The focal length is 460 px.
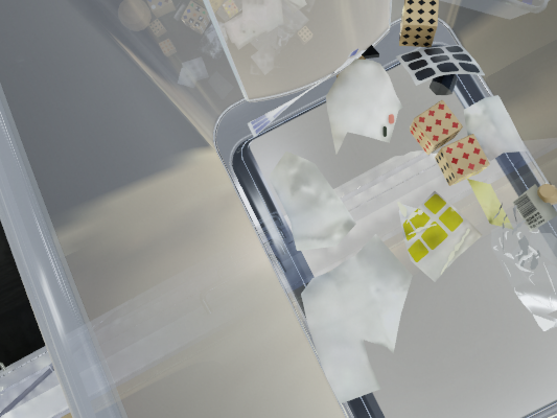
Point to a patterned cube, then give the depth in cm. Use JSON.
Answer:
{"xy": [425, 18], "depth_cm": 38.1}

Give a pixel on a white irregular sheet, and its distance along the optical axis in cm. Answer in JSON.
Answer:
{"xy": [362, 89], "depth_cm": 37.3}

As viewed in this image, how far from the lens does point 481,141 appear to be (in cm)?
38.2

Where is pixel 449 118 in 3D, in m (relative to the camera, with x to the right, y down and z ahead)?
(0.139, -0.073, 0.362)

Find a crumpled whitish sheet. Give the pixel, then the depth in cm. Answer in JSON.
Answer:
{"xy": [319, 202], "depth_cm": 39.2}

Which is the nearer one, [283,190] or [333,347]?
[333,347]

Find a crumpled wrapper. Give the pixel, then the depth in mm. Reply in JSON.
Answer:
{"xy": [549, 270], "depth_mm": 351}

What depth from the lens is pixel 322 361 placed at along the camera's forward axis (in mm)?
359

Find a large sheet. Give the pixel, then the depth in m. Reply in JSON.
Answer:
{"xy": [371, 312], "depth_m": 0.374}

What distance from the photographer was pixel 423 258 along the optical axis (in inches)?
14.71

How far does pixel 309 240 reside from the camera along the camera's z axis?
1.272 ft

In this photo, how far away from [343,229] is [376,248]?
35mm

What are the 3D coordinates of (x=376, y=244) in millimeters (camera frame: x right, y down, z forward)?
(80, 29, 369)

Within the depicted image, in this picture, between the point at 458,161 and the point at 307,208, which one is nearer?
the point at 458,161

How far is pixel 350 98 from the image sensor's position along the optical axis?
0.372 m

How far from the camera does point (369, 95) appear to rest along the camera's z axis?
0.372 m

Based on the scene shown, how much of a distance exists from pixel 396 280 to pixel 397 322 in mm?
34

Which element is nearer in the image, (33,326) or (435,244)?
(435,244)

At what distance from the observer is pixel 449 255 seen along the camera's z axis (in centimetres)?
36.8

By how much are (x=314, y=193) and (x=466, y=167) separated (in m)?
0.126

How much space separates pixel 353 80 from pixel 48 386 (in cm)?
60.2

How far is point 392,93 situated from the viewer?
375mm
